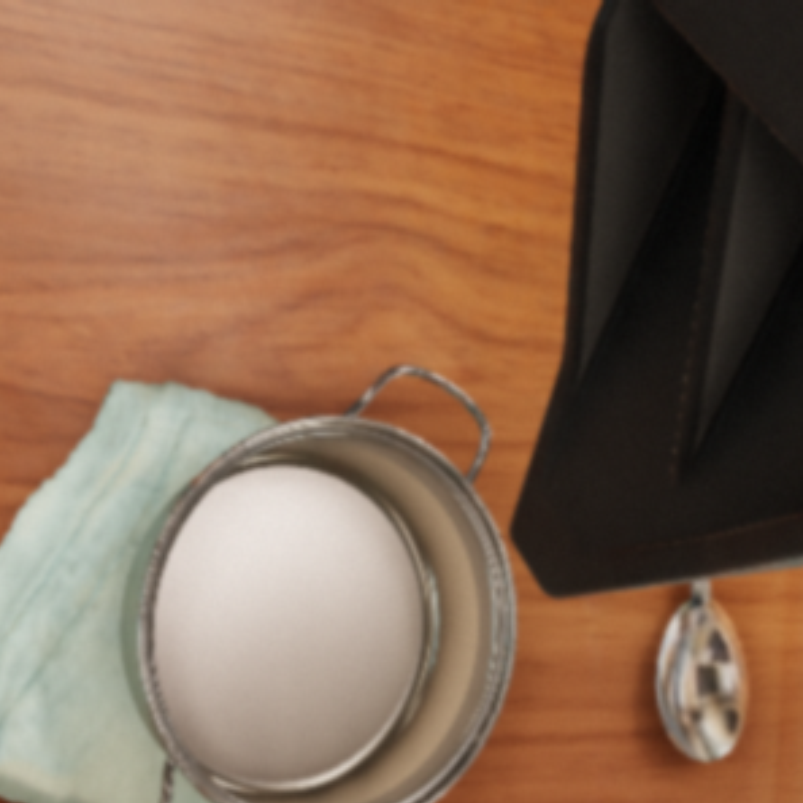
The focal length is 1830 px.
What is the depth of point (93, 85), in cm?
43.0
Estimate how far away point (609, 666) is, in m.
0.521
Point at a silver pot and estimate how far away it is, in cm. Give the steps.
Location: (342, 712)
Edge pixels: (124, 673), (516, 600)
Size in the image = sqrt((516 - 124)^2 + (673 - 600)^2) = 399 px
Actual size ≈ 9.8 cm
Depth = focal length * actual size / size in the image = 1830 * 9.8 / 399 = 44.9 cm
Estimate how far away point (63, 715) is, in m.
0.417
